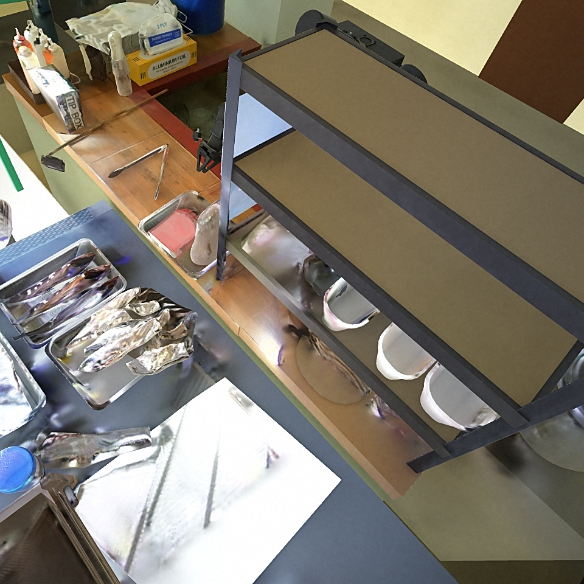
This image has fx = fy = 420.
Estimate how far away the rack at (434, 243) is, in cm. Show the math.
Real size ~ 65.5 cm
Edges: (341, 360), (489, 121)
Size in the image = sqrt((489 - 341)**2 + (360 - 121)**2) = 281 px
Distance = focal length * real size / size in the image = 420 * 65.5 / 281 = 97.9 cm
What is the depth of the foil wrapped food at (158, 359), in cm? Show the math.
Real size ~ 18.5 cm
Edges: (132, 372), (186, 346)
Size in the image = sqrt((186 - 132)**2 + (372 - 346)**2) = 60 px
Distance = focal length * real size / size in the image = 420 * 18.5 / 60 = 129.5 cm
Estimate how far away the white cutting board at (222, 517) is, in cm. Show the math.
Real size ~ 47.4 cm
Edges: (144, 448), (271, 560)
Size in the image = sqrt((271 - 144)**2 + (560 - 448)**2) = 169 px
Distance = focal length * real size / size in the image = 420 * 47.4 / 169 = 117.8 cm
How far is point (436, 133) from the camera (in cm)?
81.0
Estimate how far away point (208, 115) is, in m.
2.921
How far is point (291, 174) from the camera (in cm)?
110.9
